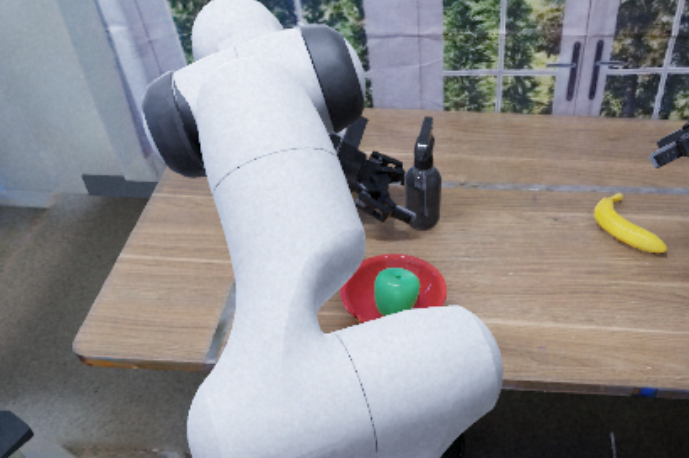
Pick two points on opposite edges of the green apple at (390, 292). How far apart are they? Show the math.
Actual size ≈ 6.8 cm
Edge pixels: (373, 292), (419, 292)
Size in pixels = 419 - 373 = 46 px
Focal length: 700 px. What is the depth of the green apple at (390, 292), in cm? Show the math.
Distance from the camera = focal length × actual size / size in pixels = 700 × 6.8 / 46 = 103.5 cm
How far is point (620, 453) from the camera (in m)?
1.931
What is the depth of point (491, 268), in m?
1.173
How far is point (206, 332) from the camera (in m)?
1.069
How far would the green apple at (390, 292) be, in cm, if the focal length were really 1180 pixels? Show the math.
Distance from the camera = focal length × actual size / size in pixels = 1180 × 6.8 / 46 = 174.4 cm
